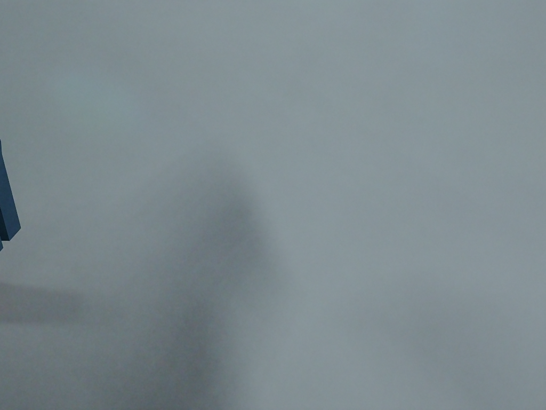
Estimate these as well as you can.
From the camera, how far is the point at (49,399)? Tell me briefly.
The camera is separated from the point at (49,399) by 13.8 centimeters.
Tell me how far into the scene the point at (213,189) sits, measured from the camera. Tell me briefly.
The point at (213,189) appears at a camera distance of 16.6 centimeters.
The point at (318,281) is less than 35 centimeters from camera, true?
yes
